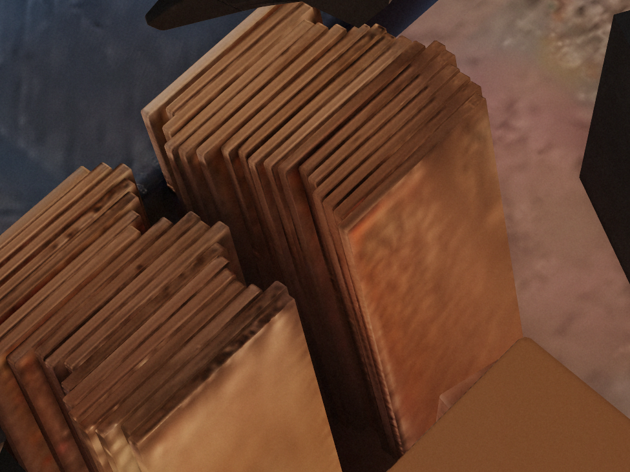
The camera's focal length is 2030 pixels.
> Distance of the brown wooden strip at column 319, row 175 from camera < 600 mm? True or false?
False
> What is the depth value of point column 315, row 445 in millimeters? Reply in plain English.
Point column 315, row 445 is at a depth of 1097 mm.
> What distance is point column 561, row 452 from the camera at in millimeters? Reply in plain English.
The depth of point column 561, row 452 is 897 mm.
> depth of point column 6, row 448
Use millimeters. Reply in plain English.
The depth of point column 6, row 448 is 1107 mm.
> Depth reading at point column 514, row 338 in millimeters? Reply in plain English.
Relative to the camera, point column 514, row 338 sits at a depth of 1224 mm.
